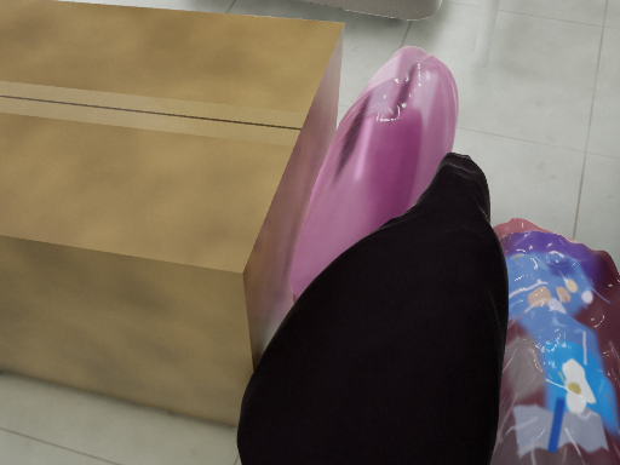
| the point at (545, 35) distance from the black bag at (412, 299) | 768mm |
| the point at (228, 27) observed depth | 934mm |
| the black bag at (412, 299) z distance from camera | 800mm |
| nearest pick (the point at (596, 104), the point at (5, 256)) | the point at (5, 256) |
